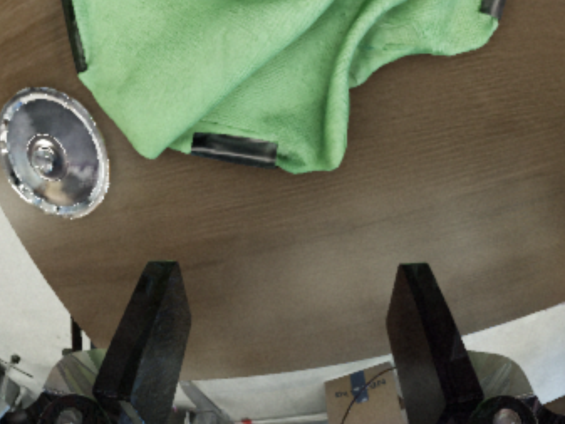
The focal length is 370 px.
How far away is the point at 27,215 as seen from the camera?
0.243m

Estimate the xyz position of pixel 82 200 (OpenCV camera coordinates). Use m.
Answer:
(-0.140, -0.006, 0.234)

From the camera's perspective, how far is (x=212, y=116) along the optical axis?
7.85 inches

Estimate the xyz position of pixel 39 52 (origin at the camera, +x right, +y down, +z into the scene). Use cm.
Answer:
(-15.1, -9.5, 17.9)

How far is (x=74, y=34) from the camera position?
0.546ft

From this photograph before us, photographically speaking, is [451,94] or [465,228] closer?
[451,94]

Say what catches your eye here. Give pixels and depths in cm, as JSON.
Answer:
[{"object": "silver pot lid", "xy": [37, 129], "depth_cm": 20.2}]

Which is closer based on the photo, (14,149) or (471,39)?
(471,39)

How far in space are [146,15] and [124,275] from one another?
192 millimetres

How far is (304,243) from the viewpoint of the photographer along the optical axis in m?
0.251

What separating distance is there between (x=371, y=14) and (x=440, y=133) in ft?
0.304

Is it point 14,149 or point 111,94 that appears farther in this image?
point 14,149

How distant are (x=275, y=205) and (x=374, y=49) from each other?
11.3 centimetres

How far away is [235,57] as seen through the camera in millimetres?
158

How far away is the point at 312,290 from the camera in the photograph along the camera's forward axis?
27.5 cm

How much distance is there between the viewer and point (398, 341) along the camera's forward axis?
0.078 m

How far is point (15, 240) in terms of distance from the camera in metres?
1.157

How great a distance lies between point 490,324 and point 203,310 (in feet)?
0.862
